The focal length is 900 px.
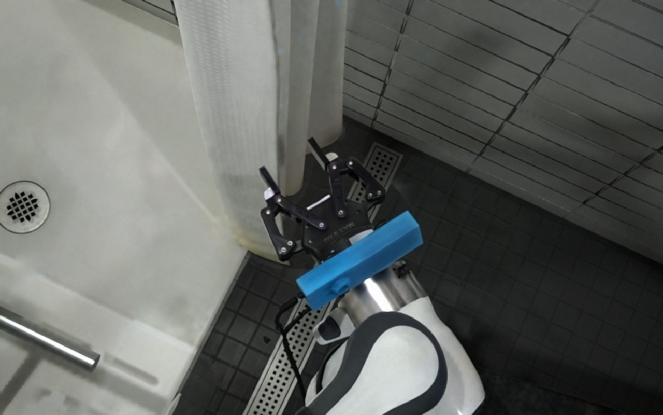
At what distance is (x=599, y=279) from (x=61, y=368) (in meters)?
1.13

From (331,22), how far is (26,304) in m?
0.98

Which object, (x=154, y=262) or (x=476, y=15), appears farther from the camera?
(x=154, y=262)

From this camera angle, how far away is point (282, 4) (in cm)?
91.0

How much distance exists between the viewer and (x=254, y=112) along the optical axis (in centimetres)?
105.6

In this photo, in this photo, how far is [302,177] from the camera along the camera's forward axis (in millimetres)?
1817

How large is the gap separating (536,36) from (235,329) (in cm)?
89.5

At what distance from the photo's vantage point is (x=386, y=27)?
58.37 inches

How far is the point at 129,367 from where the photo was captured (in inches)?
72.20

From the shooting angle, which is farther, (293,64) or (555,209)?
(555,209)

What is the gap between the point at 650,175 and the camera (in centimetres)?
155.4

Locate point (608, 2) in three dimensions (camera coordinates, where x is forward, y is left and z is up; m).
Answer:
(1.137, -0.349, 0.257)

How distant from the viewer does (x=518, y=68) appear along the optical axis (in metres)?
1.41

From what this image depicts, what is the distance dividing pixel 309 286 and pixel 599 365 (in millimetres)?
1190

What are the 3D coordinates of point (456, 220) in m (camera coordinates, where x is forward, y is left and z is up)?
(1.935, -0.267, -0.027)

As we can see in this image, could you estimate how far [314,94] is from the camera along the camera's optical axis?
1.55m

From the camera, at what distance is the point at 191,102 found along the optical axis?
196.6 centimetres

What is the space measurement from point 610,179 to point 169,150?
91.0cm

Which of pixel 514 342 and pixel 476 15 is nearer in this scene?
pixel 476 15

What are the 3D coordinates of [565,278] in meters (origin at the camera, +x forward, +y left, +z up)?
(1.926, -0.499, -0.152)

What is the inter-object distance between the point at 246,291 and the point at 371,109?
1.496 feet

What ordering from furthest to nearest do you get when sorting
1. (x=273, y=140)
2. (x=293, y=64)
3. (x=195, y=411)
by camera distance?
(x=195, y=411) > (x=293, y=64) > (x=273, y=140)

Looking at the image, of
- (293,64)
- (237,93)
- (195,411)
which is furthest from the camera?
(195,411)
